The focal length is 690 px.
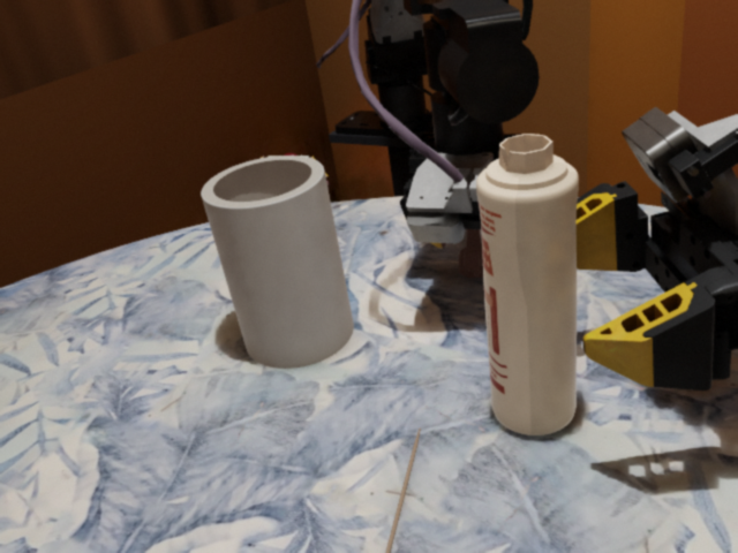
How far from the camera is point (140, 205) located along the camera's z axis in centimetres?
136.2

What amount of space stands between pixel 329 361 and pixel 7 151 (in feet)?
2.794

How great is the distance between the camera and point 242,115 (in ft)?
4.951

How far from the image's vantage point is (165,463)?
49.6 cm

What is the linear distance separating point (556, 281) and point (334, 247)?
0.663ft

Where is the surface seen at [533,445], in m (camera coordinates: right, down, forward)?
(0.109, 0.112, 0.461)

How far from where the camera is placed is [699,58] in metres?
1.065

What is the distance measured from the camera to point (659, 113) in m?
0.393

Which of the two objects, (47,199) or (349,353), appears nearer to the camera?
(349,353)

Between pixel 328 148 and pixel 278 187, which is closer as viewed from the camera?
pixel 278 187

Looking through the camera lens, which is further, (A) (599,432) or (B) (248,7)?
(B) (248,7)

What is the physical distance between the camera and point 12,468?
51.5 centimetres

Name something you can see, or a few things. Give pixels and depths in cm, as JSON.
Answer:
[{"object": "tumbler", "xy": [293, 254], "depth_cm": 51.6}, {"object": "cream bottle", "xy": [534, 219], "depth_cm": 38.0}]

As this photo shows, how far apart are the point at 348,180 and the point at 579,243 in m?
1.334

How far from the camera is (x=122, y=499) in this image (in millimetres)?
472

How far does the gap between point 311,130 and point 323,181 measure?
1.200m

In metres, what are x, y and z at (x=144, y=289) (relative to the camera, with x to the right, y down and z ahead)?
(-0.233, 0.014, 0.718)

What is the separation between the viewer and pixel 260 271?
1.706ft
